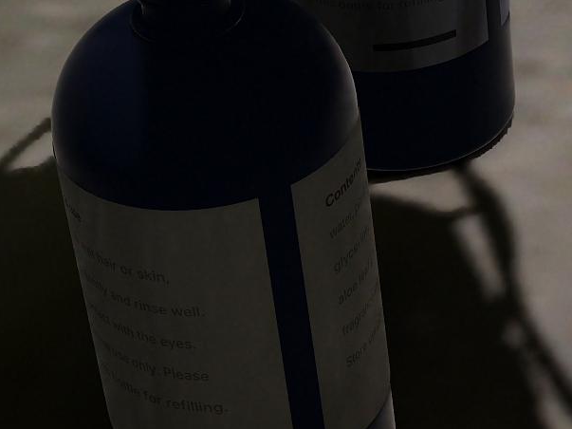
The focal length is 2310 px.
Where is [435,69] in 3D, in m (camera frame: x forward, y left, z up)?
(0.700, -0.045, 0.044)

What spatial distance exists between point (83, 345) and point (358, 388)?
136mm

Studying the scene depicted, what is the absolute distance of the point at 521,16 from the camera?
2.596ft

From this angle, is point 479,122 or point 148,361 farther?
point 479,122

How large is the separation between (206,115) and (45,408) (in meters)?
0.171

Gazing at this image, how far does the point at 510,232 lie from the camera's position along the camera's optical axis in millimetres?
691

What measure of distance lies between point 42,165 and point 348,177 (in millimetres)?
241

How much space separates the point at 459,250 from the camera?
0.686m

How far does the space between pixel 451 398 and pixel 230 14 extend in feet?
0.524

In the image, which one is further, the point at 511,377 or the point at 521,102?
the point at 521,102

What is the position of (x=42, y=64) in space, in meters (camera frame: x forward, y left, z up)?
(0.803, 0.085, 0.052)

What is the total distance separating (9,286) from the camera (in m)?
0.698

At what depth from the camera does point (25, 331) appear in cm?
67.9

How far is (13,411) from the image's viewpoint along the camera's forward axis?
649 millimetres

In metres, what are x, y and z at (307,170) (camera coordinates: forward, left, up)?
(0.515, -0.005, 0.010)

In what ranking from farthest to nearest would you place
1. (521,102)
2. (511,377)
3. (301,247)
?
1. (521,102)
2. (511,377)
3. (301,247)

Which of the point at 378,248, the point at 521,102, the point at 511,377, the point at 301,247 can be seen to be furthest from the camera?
the point at 521,102

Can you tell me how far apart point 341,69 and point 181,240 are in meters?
0.054

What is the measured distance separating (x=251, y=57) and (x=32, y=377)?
0.183 m

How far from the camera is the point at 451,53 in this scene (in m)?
0.699

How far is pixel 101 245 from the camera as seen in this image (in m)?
0.528

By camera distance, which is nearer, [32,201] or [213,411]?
[213,411]

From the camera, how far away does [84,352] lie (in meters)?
0.667
